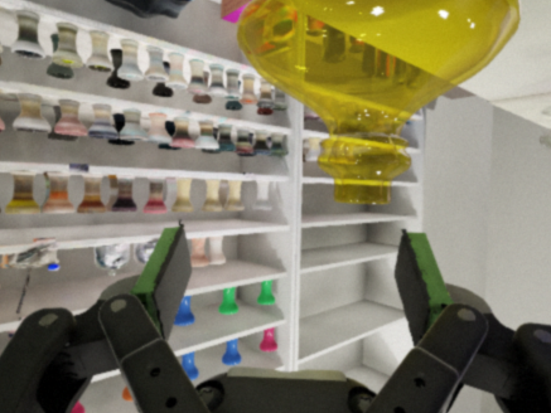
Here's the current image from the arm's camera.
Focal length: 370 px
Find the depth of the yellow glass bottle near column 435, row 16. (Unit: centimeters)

14.8 cm from the camera.

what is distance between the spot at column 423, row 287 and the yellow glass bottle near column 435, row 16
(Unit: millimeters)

It's about 107 mm.

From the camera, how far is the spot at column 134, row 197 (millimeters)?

Close to 1157 mm.

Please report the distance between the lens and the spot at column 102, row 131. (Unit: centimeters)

The spot at column 102, row 131 sits about 81.3 cm away.

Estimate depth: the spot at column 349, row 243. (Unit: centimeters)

It's about 185.9 cm away.

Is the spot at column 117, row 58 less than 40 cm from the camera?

No.

